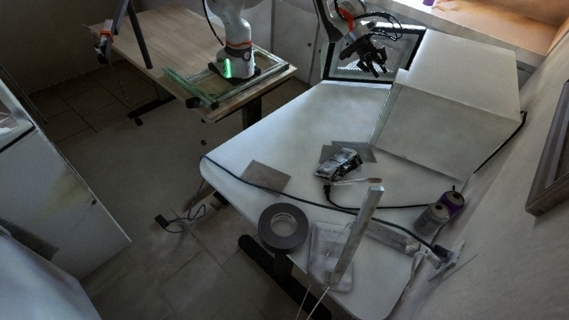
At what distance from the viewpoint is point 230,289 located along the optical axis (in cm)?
143.9

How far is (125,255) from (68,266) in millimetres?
259

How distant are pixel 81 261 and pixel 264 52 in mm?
1436

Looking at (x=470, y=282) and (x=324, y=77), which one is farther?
(x=324, y=77)

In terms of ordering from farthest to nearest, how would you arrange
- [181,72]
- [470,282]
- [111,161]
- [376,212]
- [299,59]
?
[299,59], [111,161], [181,72], [376,212], [470,282]

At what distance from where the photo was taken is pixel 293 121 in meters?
1.21

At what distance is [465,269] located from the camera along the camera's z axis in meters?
0.50

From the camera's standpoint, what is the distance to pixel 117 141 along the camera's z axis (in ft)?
6.71

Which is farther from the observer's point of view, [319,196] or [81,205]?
[81,205]

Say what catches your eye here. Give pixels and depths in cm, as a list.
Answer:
- silver crumpled packet (330, 172): 98.3 cm
- power cable (441, 250): 61.3 cm
- grey soda can (432, 223): 82.5 cm
- white folding fixture (336, 280): 74.8 cm
- dark grey tape roll (264, 232): 80.9 cm

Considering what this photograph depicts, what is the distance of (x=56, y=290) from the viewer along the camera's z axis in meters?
1.01

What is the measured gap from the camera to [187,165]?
1949 millimetres

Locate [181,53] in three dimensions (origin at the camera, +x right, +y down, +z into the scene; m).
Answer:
(-0.570, -0.590, 1.510)

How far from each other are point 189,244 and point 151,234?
9.38 inches

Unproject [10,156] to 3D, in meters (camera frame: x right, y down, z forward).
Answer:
(-0.884, -0.011, 0.878)

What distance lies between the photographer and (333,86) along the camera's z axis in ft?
4.63

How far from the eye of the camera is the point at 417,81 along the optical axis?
0.92 meters

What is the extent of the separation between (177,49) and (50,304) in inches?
50.56
